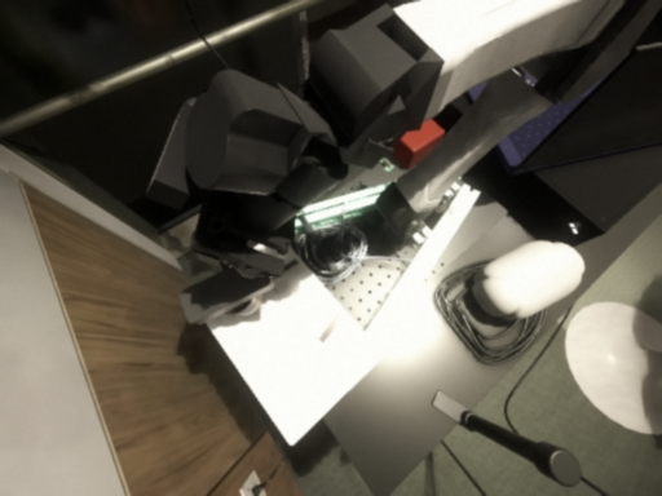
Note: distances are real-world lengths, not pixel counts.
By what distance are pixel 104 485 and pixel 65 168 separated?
44.74 inches

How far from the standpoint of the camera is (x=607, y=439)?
125.7 cm

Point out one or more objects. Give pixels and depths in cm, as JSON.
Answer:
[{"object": "white case", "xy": [520, 291], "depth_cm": 45.0}]

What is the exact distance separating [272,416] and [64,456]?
328mm

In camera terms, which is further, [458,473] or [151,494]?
[458,473]

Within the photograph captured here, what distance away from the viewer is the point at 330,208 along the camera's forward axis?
0.574m

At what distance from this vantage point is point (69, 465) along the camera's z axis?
42.5 cm

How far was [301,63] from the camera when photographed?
1.297 m

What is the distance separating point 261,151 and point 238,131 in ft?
0.065

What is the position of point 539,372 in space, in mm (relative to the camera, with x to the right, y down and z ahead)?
(1038, 620, 1361)

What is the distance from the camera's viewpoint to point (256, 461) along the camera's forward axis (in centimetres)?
98.8

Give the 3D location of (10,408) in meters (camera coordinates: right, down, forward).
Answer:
(-0.468, 0.235, 0.400)

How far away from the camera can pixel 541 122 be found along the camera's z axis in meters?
0.529

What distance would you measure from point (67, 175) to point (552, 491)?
2.385 metres

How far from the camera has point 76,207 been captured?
91.8 cm

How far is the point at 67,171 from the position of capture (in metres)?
1.070

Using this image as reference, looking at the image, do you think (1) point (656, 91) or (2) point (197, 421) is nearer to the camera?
(1) point (656, 91)

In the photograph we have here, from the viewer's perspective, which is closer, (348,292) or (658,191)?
(348,292)
